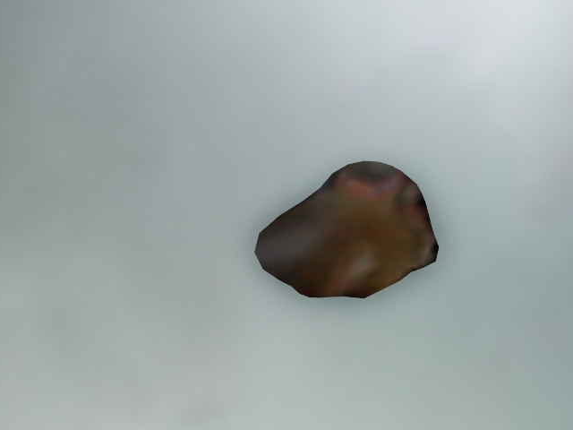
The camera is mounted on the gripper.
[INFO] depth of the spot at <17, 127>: 167mm
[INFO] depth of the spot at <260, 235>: 161mm
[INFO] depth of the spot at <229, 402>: 170mm
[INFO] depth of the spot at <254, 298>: 168mm
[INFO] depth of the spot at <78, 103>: 166mm
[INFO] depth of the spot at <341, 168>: 164mm
